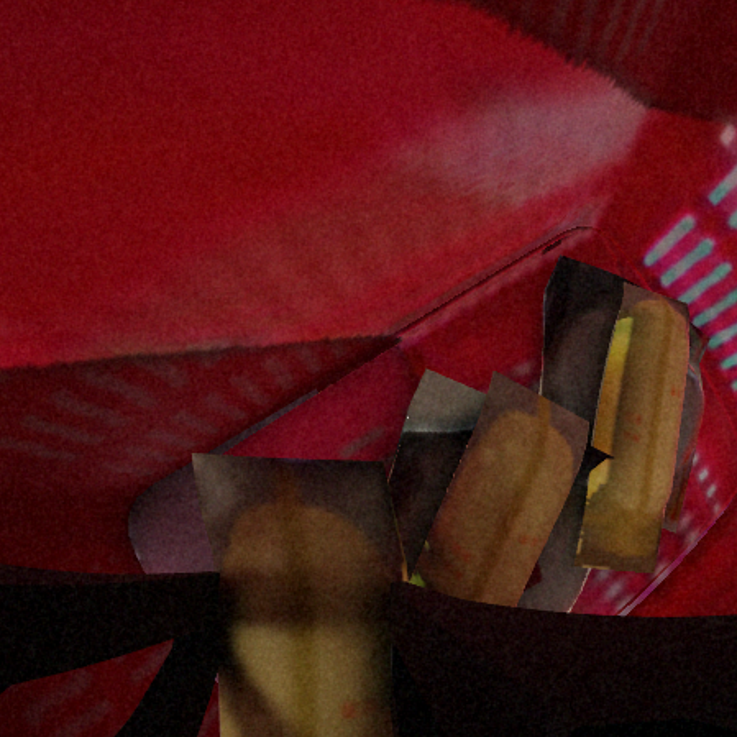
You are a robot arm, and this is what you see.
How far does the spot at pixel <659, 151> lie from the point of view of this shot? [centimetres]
About 13.8 centimetres.
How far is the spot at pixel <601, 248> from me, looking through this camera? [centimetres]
About 19.1 centimetres.
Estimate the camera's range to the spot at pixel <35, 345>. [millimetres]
About 68 millimetres.
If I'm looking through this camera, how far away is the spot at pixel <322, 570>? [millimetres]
About 69 millimetres.
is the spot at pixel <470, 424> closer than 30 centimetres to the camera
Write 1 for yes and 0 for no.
1
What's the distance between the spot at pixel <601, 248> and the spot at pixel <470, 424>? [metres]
About 0.121 metres.
